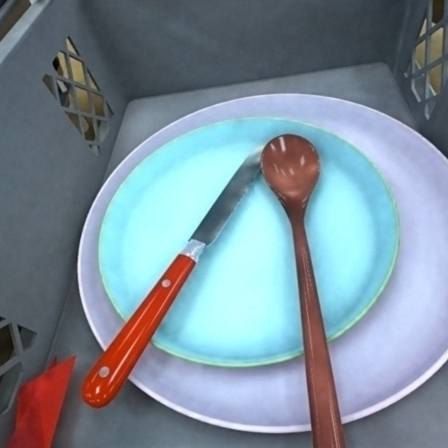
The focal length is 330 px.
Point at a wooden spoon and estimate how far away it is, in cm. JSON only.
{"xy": [289, 164], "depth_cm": 24.5}
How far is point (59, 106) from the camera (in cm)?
23.9
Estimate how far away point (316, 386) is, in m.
0.135
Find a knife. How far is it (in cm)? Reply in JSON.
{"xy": [144, 327], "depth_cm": 16.6}
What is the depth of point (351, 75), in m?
0.307
